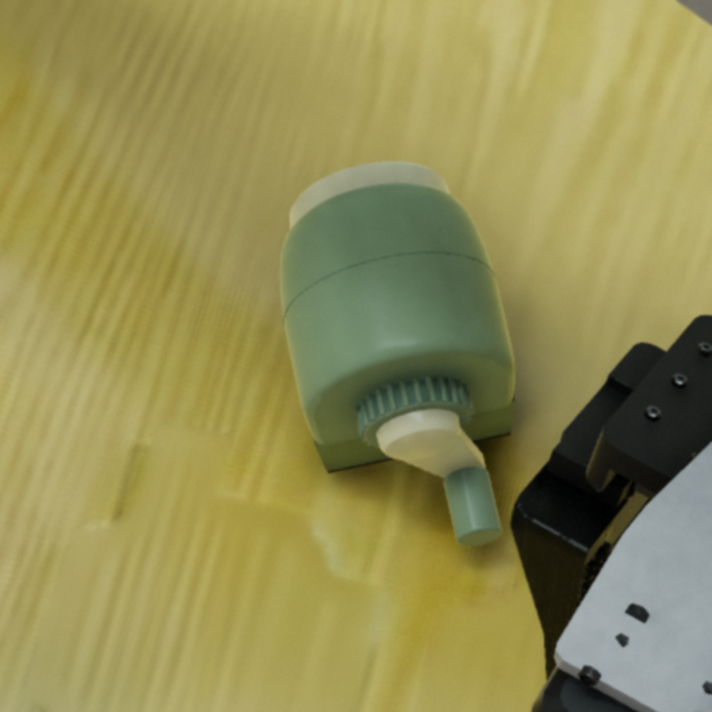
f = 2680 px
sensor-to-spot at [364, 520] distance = 805 millimetres
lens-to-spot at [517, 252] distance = 836 millimetres
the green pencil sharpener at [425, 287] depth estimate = 748 millimetres
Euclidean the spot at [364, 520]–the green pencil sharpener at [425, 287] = 90 millimetres
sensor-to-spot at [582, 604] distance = 543 millimetres
